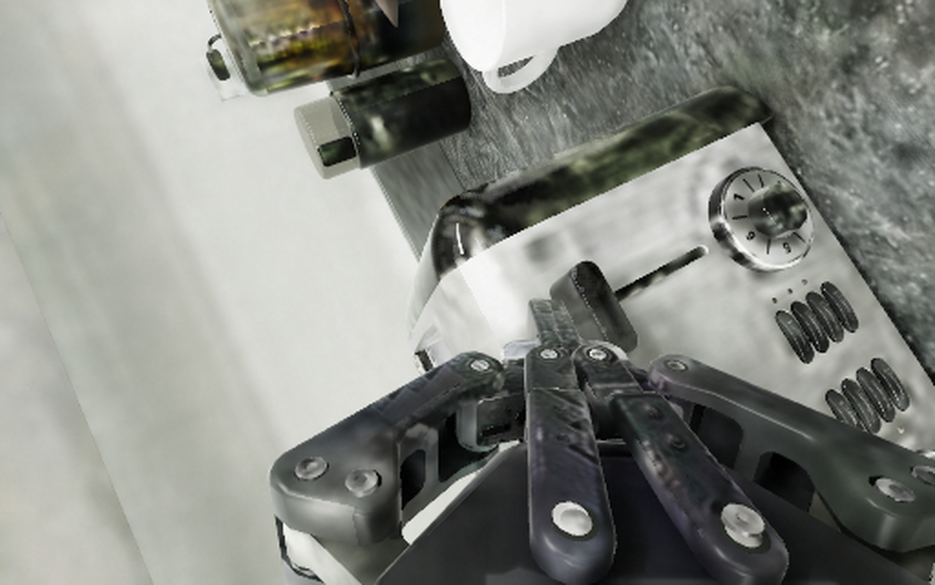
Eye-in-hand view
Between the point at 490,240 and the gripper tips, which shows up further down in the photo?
the gripper tips
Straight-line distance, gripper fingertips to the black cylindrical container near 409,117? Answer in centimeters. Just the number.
38.7
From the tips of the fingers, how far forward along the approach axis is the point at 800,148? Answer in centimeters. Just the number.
8.9
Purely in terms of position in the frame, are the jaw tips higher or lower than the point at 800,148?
lower
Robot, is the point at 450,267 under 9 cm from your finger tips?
yep
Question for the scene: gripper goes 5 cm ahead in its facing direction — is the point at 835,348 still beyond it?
nope
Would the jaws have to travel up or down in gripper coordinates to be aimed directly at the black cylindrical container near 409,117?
up
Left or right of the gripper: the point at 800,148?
right
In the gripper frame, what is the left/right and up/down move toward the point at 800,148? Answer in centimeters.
right: 13.6 / up: 5.0
